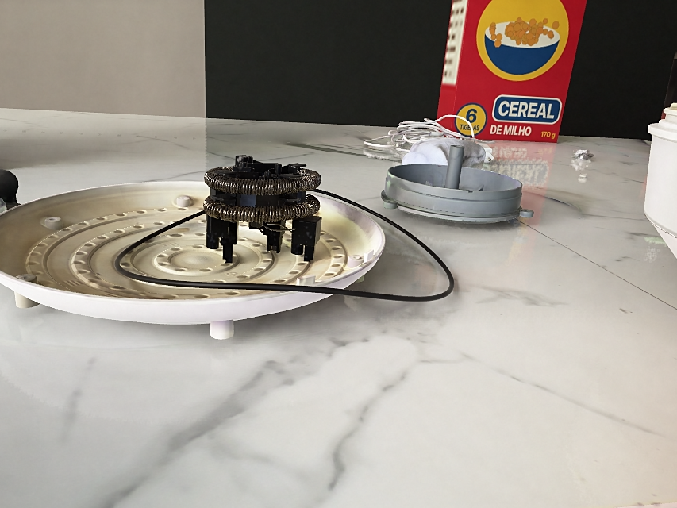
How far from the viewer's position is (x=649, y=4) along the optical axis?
1.978 metres

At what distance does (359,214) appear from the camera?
1.015 feet

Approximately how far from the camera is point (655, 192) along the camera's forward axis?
9.33 inches

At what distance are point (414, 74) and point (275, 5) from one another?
1.798 feet

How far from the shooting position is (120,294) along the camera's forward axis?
0.220 m

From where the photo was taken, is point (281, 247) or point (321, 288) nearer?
point (321, 288)

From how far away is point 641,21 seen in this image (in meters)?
1.996

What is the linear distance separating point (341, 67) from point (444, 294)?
173.6 centimetres

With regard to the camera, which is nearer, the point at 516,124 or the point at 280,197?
the point at 280,197

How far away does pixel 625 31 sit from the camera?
199.6cm

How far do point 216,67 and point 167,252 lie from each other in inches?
64.94

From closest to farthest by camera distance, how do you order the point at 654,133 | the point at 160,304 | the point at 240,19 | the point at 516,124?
the point at 160,304
the point at 654,133
the point at 516,124
the point at 240,19

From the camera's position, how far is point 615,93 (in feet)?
6.811

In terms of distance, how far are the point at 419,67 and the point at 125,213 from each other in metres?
1.759

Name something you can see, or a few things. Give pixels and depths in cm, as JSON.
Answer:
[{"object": "black rubber ring", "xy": [348, 293], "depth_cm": 20.0}, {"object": "grey plastic round cap", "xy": [439, 202], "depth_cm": 37.4}, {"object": "black heating element", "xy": [243, 186], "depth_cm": 23.4}]

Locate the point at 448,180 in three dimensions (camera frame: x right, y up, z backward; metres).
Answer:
(0.087, 0.059, -0.417)

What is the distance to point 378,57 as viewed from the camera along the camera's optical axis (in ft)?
6.092

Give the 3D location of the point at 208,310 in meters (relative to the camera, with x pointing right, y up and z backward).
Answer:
(-0.047, -0.020, -0.183)
